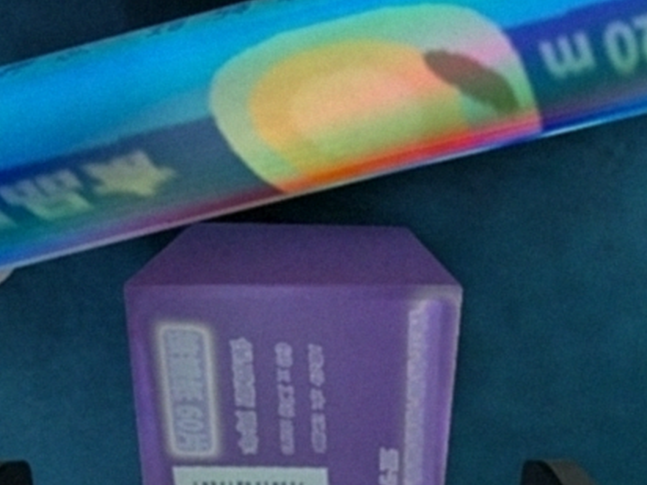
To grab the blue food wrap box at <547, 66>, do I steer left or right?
right
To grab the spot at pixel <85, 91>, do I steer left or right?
left
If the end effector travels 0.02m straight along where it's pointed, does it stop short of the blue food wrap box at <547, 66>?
nope
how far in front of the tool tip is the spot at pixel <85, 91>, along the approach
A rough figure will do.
1cm
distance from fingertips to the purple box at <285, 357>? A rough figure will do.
2cm
